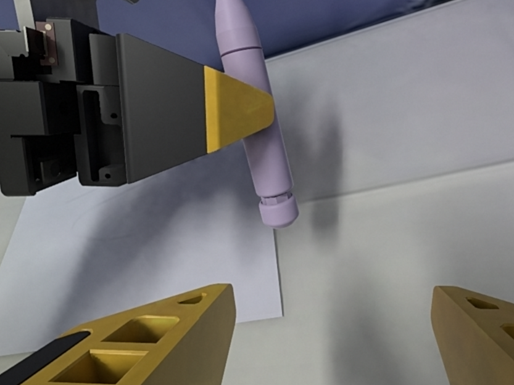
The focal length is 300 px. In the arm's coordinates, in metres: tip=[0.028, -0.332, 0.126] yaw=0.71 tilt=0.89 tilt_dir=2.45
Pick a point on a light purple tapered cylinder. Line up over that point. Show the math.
Light purple tapered cylinder: at (234, 23)
Going straight down, the gripper lands at: (369, 317)
Offset right in the image ≈ -0.039 m
Offset up in the image ≈ 0.119 m
Image right, in the arm's axes = (cos(yaw), sin(yaw)) = (cos(0.71), sin(0.71)) = (0.758, 0.652)
Image up, in the arm's axes = (-sin(yaw), cos(yaw)) = (-0.652, 0.758)
Move = offset right × image right + offset up × image up = -0.039 × (0.758, 0.652) + 0.119 × (-0.652, 0.758) = (-0.107, 0.065) m
Target = tip + move = (0.028, -0.332) + (-0.107, 0.065) = (-0.079, -0.267) m
Length of the move = √((-0.107)² + 0.065²) = 0.125 m
Lined up already (within 0.02 m)? 0.125 ≥ 0.02, so no
